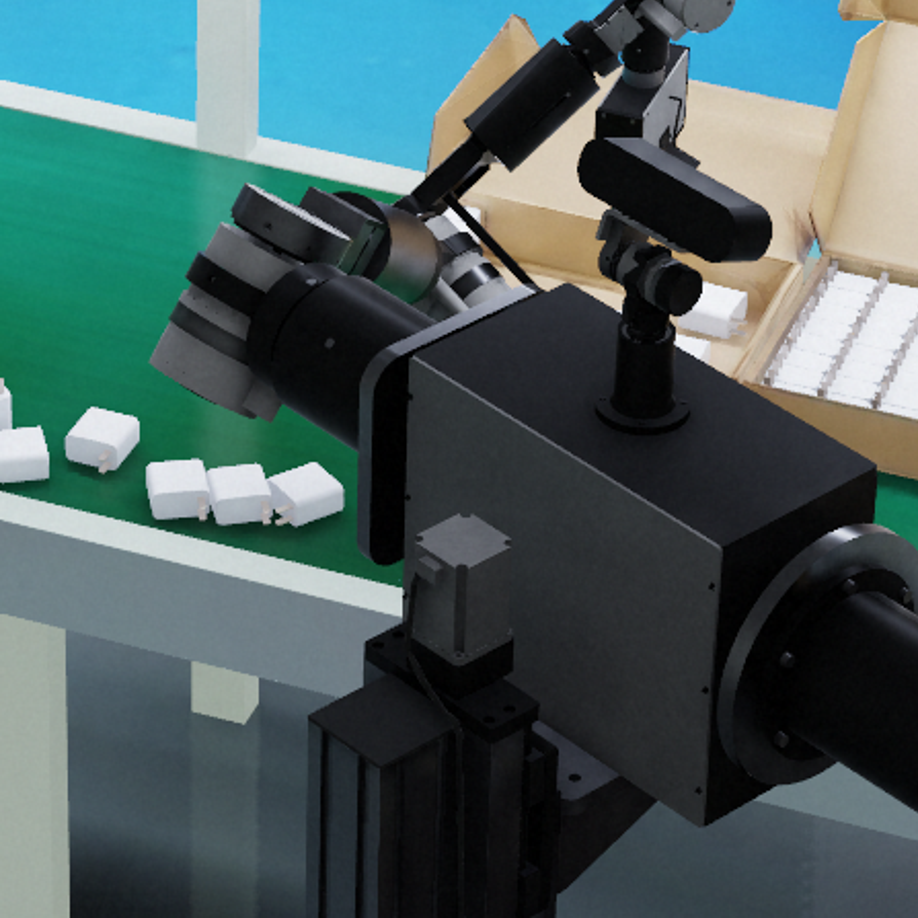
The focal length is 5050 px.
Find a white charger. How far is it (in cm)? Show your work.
Pixel: (187, 481)
Opposite edges: (147, 489), (208, 489)
Size in the image = 208 - 147 = 61 px
Real size: about 5.4 cm
Distance from the camera = focal length * real size / size in the image = 5050 * 5.4 / 61 = 447.0 cm
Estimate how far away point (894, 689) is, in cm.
355.5
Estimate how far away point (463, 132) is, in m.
4.919
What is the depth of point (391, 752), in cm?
361.9
